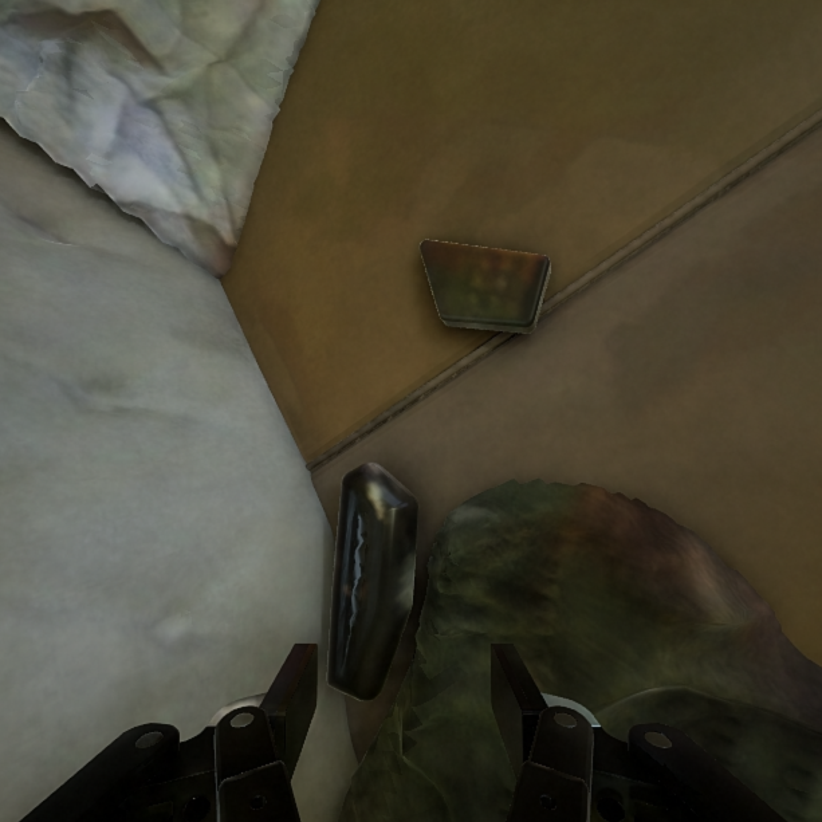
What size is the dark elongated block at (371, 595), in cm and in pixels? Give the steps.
Physical span ≈ 14.2 cm
Edge pixels: (363, 701), (382, 466)
Apparent span = √((382 - 363)² + (701 - 466)²) = 236 px
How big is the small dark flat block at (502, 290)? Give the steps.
Physical span ≈ 7.6 cm
Edge pixels: (429, 281), (544, 296)
Apparent span = √((544 - 429)² + (296 - 281)²) = 116 px
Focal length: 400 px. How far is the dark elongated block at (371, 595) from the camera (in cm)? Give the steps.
Depth = focal length × physical span / apparent span = 400 × 14.2 / 236 = 24.1 cm
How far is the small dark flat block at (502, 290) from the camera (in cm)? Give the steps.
Depth = focal length × physical span / apparent span = 400 × 7.6 / 116 = 26.2 cm
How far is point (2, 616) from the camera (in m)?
0.19
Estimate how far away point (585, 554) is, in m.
0.23
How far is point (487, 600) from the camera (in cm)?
23.1
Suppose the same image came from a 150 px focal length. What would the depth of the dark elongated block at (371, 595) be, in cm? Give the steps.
Depth = focal length × physical span / apparent span = 150 × 14.2 / 236 = 9.0 cm
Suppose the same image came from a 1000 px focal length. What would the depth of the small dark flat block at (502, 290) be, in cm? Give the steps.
Depth = focal length × physical span / apparent span = 1000 × 7.6 / 116 = 65.5 cm
